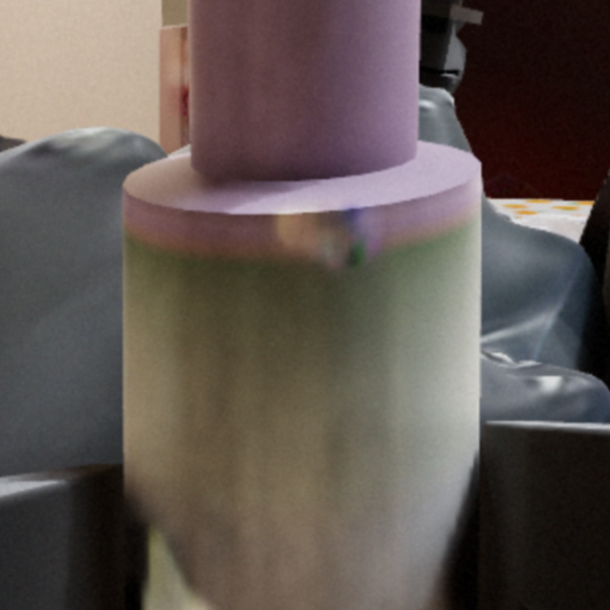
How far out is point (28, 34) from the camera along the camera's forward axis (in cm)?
148.1

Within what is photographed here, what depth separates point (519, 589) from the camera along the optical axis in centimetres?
6.4

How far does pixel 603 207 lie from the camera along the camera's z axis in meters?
0.223

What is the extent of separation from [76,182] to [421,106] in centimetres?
10.4

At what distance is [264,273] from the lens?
60 millimetres

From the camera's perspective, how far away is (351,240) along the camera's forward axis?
0.198 ft

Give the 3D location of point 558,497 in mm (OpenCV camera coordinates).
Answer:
(12, 9, 55)

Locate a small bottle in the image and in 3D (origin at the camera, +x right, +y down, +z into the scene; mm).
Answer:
(336, 601), at (2, 16, 65)

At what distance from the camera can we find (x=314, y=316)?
0.199 ft

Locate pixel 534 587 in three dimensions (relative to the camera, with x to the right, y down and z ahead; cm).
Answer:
(1.2, 1.4, 6.0)

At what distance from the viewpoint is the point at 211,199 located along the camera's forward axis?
0.062 meters

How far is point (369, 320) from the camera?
0.062 meters
